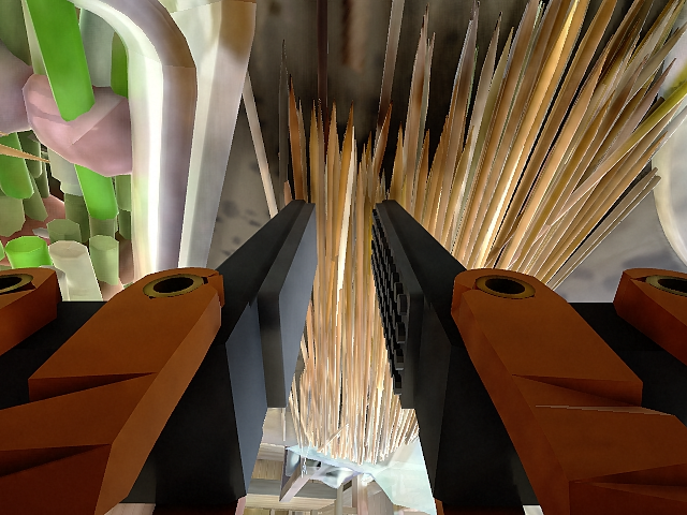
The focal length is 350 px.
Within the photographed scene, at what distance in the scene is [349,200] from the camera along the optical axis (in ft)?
0.367

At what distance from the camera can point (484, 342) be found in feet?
0.096

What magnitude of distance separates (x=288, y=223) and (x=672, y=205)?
0.134m

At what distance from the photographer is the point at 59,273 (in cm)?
8.2

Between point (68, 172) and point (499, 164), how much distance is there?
0.116 metres

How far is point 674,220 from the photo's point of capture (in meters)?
0.127

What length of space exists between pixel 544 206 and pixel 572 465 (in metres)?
0.117

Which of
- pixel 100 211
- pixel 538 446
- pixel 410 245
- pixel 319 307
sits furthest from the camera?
pixel 319 307

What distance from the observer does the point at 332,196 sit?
11.3 cm

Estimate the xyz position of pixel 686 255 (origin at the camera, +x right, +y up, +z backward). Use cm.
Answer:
(13.9, 0.1, -14.2)

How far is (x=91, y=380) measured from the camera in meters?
0.025

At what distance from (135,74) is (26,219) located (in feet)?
0.232

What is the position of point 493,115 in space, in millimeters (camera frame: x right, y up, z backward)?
(42, 39, -98)

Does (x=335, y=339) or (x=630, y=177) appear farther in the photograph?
(x=335, y=339)

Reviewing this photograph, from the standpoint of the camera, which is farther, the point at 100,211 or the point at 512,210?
the point at 512,210

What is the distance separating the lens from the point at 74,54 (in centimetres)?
6.5

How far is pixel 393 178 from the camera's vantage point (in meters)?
0.103

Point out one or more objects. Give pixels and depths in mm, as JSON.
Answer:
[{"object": "skewer", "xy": [321, 191], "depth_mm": 111}]
